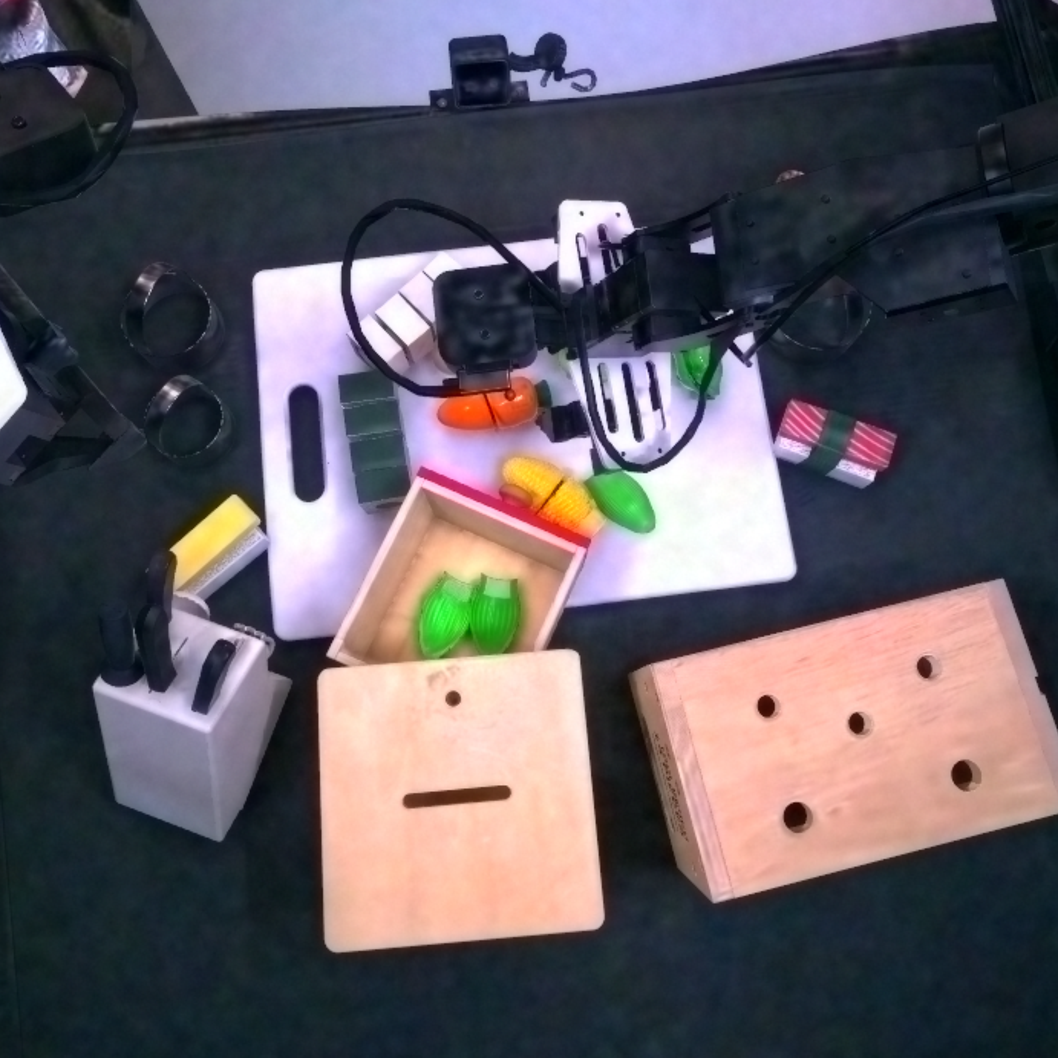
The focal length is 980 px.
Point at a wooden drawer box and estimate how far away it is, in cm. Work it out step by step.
Pixel: (444, 830)
Opposite edges: (442, 658), (465, 941)
Apparent span = sqrt((465 - 442)**2 + (941 - 658)**2) = 284 px
Real span ~ 15.1 cm
Depth = focal length * real span / apparent span = 980 * 15.1 / 284 = 52.1 cm
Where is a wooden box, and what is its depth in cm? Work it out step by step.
Pixel: (717, 767)
Opposite edges: (658, 790), (1039, 690)
Apparent span = sqrt((1039 - 658)**2 + (790 - 690)**2) = 394 px
Real span ~ 21.9 cm
Depth = focal length * real span / apparent span = 980 * 21.9 / 394 = 54.5 cm
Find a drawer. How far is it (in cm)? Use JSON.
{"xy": [421, 555], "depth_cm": 67.5}
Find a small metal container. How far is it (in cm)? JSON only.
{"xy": [207, 458], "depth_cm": 68.5}
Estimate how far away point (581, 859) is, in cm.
53.6
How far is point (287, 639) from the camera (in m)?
0.666
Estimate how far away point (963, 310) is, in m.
0.392
